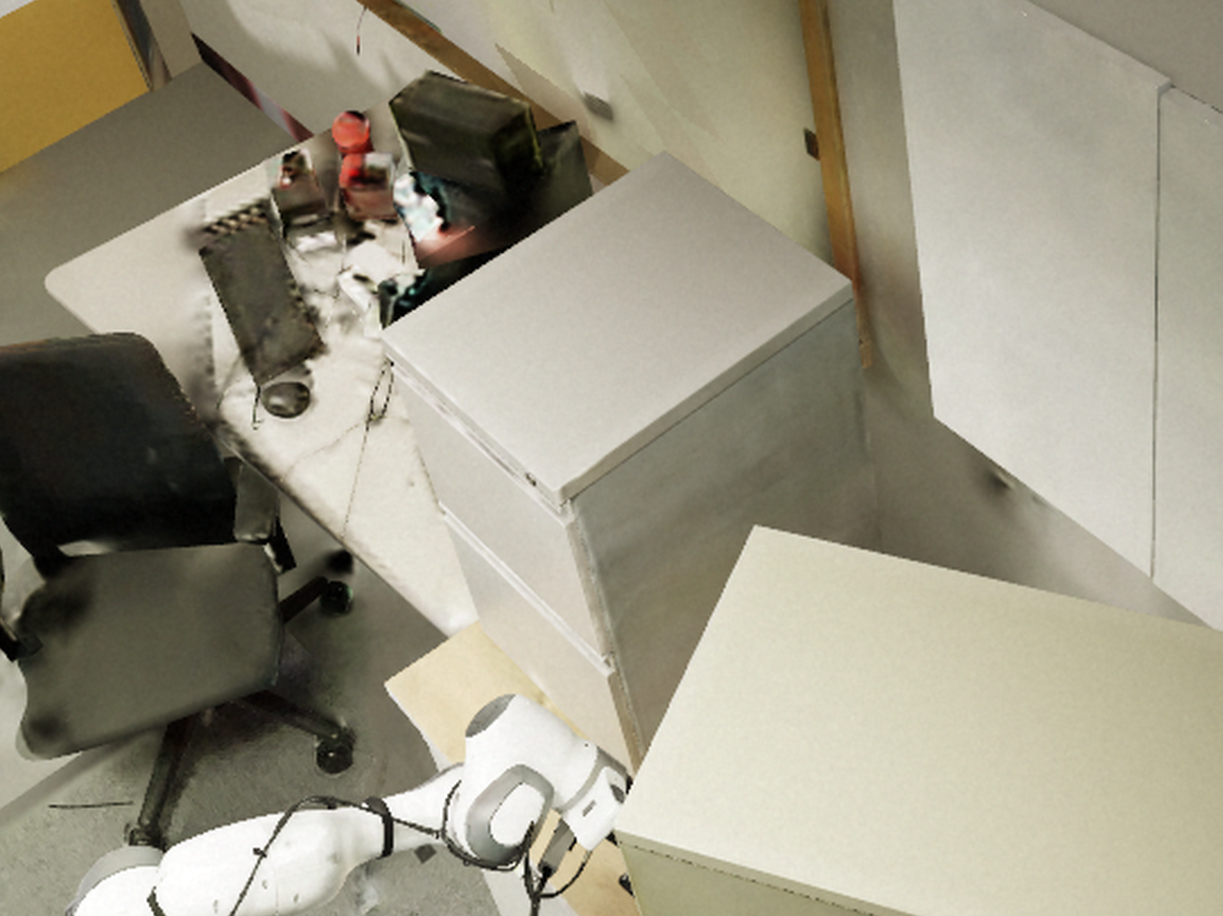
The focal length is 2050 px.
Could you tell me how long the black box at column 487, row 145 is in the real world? I make the black box at column 487, row 145 about 0.28 m.
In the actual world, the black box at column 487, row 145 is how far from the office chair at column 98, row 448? Around 0.91 m, point to point.
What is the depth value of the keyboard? 3.90 m or so.
